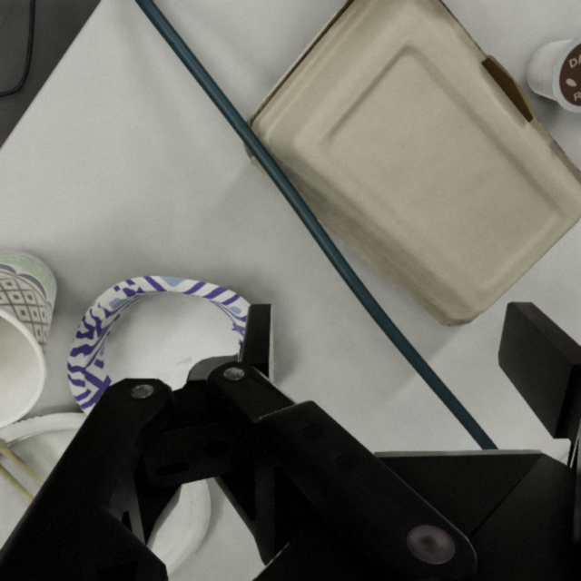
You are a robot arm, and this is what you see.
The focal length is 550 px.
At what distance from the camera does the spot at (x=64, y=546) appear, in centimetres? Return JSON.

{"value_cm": 7.4}

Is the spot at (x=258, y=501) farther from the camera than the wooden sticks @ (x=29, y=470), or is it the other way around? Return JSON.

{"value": "wooden sticks @ (x=29, y=470)"}

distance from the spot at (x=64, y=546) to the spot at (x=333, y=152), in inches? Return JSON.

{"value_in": 11.4}

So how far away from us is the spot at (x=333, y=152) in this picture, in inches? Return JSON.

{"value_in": 13.1}

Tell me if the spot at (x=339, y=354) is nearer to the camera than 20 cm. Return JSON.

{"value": false}

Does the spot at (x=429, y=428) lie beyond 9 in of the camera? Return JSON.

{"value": true}

